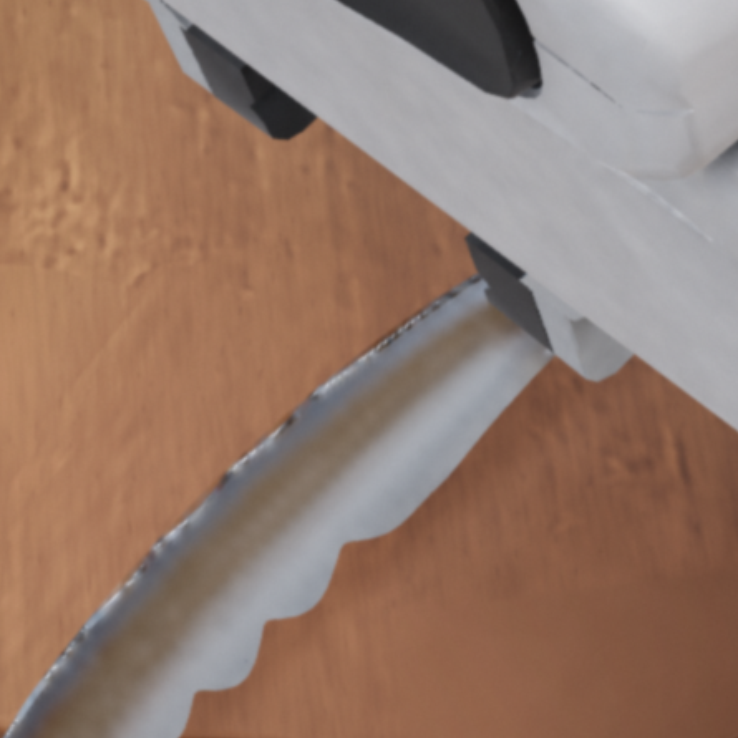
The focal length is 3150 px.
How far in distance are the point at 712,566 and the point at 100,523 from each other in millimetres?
88

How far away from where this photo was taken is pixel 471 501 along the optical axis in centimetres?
45.1

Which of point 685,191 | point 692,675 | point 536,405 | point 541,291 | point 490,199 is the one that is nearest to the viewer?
point 685,191

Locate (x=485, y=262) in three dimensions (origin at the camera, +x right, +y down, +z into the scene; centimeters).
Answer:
(1.2, -1.1, 31.9)

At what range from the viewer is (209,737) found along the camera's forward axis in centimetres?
43.4

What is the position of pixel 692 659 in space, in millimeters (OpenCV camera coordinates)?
(44, 40, 433)

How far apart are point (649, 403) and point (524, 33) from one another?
275mm

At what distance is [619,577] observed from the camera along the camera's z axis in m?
0.442

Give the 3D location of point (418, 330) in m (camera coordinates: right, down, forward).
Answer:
(0.005, -0.004, 0.348)

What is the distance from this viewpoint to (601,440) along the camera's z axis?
455mm

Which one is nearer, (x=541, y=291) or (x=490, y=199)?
(x=490, y=199)

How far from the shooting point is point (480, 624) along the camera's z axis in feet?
1.442

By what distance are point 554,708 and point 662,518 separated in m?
0.034

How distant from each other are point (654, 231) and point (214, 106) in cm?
26.3

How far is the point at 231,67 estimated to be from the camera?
335 mm

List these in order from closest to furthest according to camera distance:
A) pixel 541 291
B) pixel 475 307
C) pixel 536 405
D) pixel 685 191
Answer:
1. pixel 685 191
2. pixel 541 291
3. pixel 475 307
4. pixel 536 405

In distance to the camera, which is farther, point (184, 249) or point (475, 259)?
point (184, 249)

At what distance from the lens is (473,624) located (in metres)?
0.440

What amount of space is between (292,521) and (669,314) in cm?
10.5

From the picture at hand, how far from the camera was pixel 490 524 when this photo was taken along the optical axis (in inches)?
17.66

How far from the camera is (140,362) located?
47.1cm

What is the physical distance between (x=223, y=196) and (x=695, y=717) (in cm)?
11.6

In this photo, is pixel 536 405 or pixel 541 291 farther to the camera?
pixel 536 405
